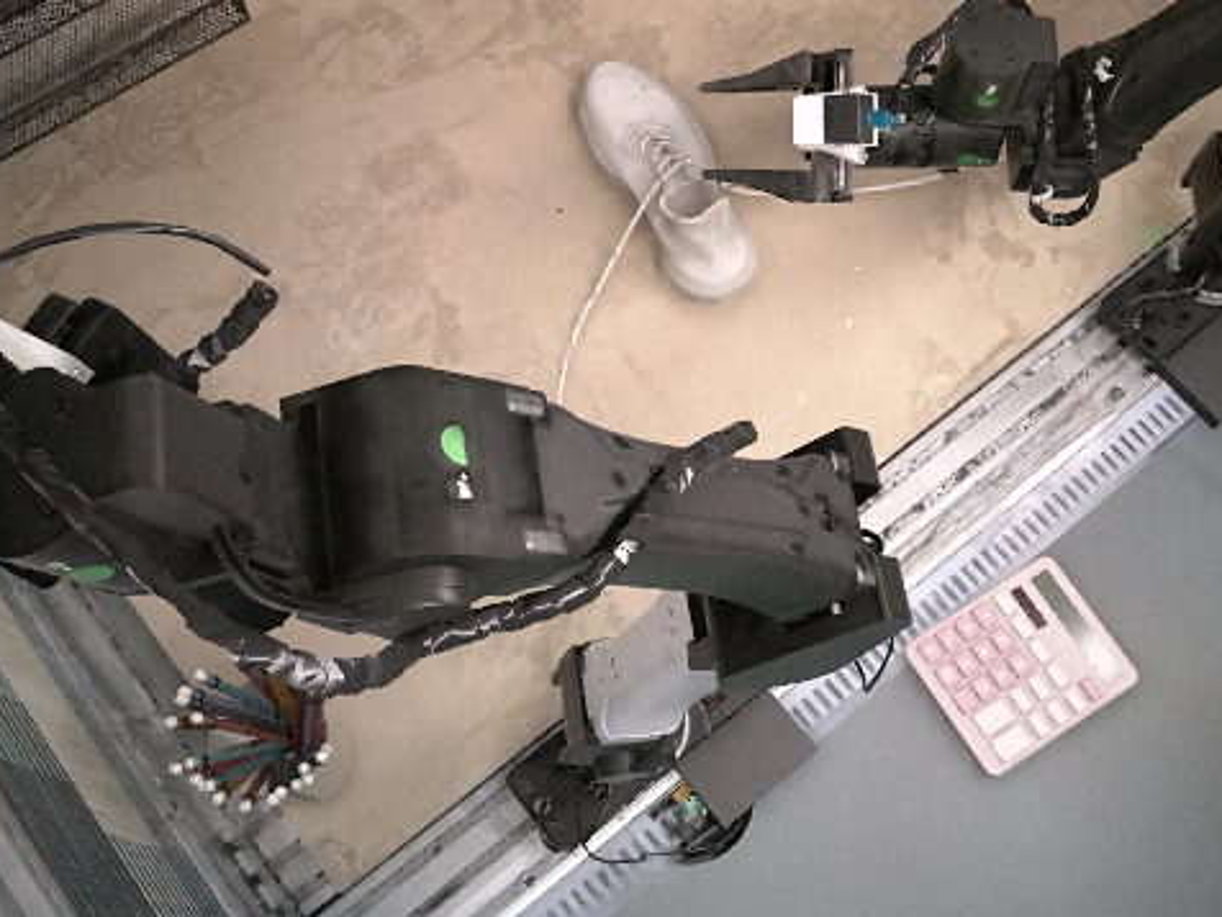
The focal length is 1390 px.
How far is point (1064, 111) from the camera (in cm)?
94.2
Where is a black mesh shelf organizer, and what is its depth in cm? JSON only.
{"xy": [219, 34], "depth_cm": 114.7}
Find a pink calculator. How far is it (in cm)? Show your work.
Pixel: (992, 689)
Edge pixels: (943, 716), (1093, 613)
Size in pixels = √((1093 - 943)² + (716 - 613)²) = 182 px
Real size ≈ 14.4 cm
Depth = focal length × real size / size in pixels = 1390 × 14.4 / 182 = 110.0 cm
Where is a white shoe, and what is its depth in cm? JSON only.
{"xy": [643, 139], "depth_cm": 115.4}
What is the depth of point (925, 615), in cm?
107.6
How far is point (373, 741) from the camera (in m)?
1.033
